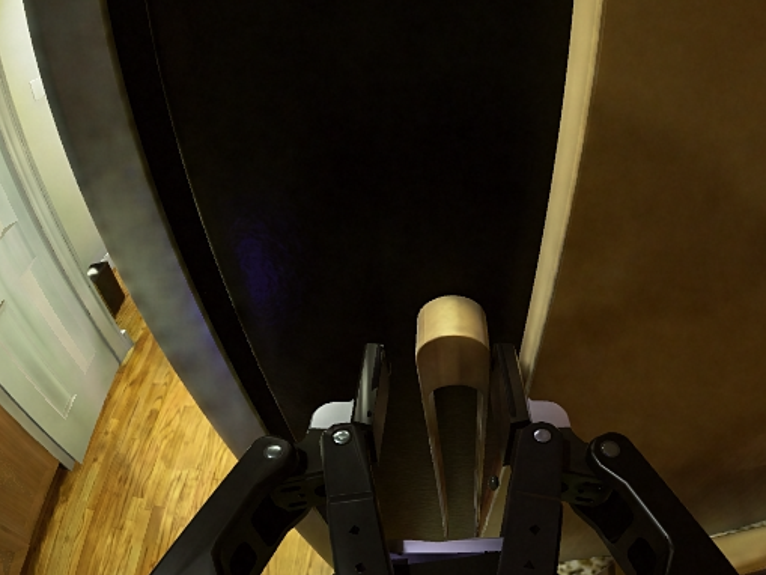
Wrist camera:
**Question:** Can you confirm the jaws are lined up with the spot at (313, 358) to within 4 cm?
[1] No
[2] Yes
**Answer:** 1

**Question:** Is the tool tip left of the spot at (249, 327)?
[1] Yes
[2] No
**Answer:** 2

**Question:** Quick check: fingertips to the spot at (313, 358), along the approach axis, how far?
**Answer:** 1.6 cm

